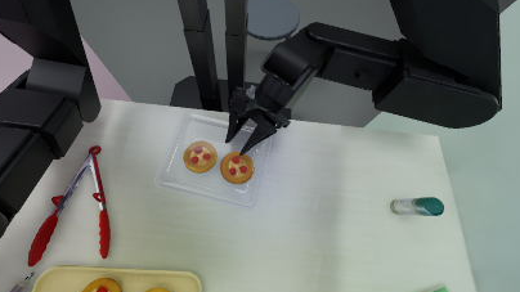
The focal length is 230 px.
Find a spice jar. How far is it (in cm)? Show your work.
Pixel: (406, 206)
Endpoints: (390, 207), (414, 207)
Size in pixels = 414 − 390 = 24 px
Real size ≈ 5.1 cm
Depth = focal length × real size / size in pixels = 230 × 5.1 / 24 = 48.9 cm
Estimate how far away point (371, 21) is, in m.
1.812
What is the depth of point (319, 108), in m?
1.469
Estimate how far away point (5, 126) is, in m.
0.346
